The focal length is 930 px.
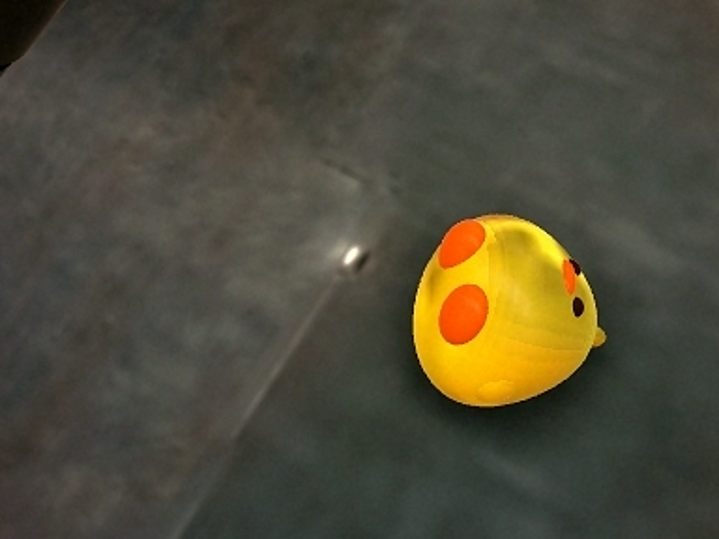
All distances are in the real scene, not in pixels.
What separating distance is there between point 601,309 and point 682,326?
16mm

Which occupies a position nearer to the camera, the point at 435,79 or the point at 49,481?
the point at 49,481

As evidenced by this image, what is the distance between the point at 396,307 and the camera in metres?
0.20

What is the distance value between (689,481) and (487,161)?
0.256 ft

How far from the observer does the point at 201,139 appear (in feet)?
0.71

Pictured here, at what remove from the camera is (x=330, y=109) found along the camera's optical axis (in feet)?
0.71

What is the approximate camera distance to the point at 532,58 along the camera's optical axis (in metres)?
0.21

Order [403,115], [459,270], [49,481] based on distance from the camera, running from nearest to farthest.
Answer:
[459,270] → [49,481] → [403,115]

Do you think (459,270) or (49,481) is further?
(49,481)

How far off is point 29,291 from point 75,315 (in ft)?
0.04

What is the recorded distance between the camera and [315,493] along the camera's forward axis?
0.18 m

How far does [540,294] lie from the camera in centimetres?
15.8

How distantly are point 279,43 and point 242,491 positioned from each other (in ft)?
0.35

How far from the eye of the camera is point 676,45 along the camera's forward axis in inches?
8.25

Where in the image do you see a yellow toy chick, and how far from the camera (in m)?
(515, 341), 0.157 m

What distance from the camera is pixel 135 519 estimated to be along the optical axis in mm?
186

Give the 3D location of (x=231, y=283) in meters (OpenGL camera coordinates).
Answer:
(-0.028, -0.003, -0.202)

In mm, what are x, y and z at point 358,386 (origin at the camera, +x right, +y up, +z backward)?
(0, -24, -190)
